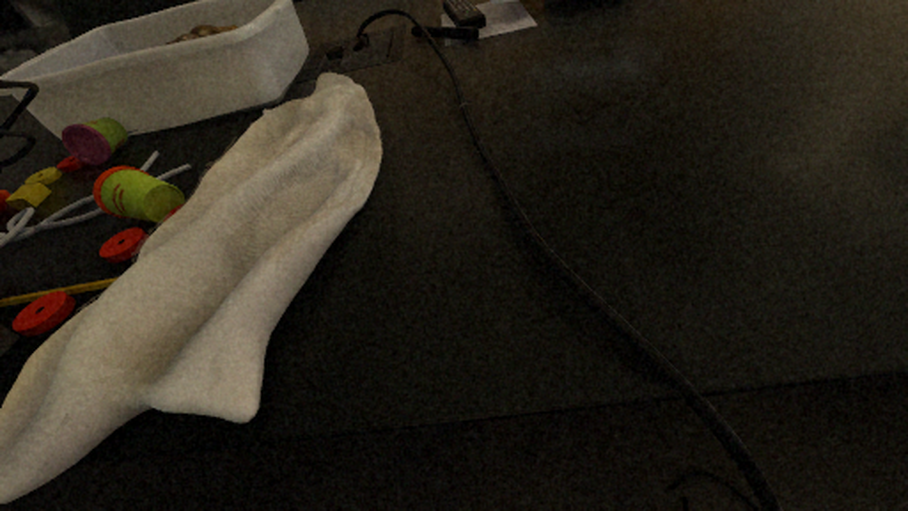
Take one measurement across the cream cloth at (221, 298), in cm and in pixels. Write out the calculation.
Physical size ~ 33.4 cm
Edge pixels: (65, 469), (379, 127)
Size in pixels = sqrt((379 - 65)**2 + (469 - 127)**2) = 464 px
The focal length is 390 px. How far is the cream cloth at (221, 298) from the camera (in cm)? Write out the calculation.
Distance = focal length * physical size / size in pixels = 390 * 33.4 / 464 = 28.1 cm
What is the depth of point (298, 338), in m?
0.235
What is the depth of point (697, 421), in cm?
82.3
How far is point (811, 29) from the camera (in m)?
0.391
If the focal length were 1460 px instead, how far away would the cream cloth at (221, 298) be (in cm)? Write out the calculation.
Distance = focal length * physical size / size in pixels = 1460 * 33.4 / 464 = 105.1 cm
